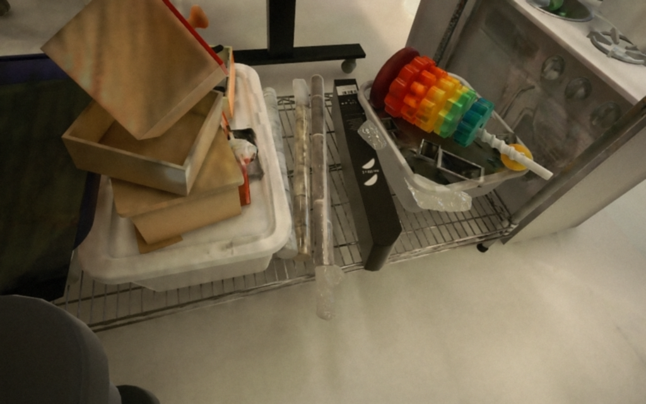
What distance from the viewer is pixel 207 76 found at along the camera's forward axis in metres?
0.347

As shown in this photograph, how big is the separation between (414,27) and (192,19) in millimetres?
964

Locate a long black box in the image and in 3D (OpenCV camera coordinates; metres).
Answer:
(363, 181), at (0.080, -0.040, 0.647)

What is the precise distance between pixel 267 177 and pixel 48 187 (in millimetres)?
284

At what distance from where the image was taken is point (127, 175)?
0.384 m

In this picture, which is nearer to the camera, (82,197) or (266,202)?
(82,197)

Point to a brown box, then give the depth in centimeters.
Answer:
(122, 73), 33.0 centimeters

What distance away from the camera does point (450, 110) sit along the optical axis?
0.671 m

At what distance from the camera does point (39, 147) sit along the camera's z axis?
437 millimetres

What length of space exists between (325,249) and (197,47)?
1.316 feet

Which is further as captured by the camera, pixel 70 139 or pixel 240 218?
pixel 240 218

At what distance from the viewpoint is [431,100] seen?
67.7 centimetres

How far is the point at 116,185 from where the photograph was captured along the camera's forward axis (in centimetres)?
40.8

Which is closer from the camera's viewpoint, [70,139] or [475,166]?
[70,139]

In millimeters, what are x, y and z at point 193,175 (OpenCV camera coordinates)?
(-160, -33, 406)

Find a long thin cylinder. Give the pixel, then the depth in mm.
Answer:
[301,208], 686 mm

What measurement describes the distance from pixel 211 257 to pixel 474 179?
519mm

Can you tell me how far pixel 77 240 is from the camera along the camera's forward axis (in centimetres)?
38.0

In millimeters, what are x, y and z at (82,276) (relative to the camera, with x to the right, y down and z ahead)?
(-438, 136, 598)

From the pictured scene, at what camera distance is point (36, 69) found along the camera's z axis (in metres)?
0.540
